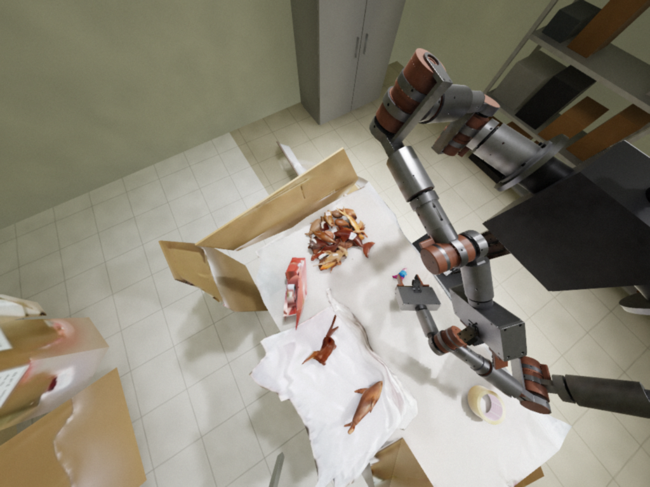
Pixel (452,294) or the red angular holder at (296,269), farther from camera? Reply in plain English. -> The red angular holder at (296,269) lies farther out.
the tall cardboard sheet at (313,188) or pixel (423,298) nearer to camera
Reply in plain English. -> Pixel (423,298) is closest.
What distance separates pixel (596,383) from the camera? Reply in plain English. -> Depth: 0.501 metres.
